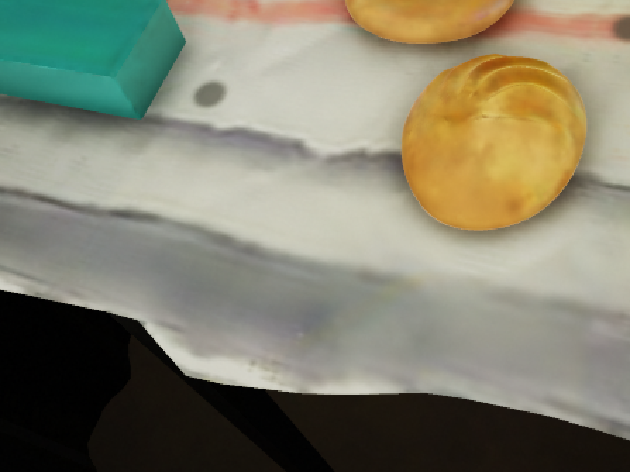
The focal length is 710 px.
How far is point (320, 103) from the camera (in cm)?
17.4
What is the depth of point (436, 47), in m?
0.175
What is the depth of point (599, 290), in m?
0.136
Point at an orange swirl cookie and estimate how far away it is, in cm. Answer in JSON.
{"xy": [501, 158], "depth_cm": 14.3}
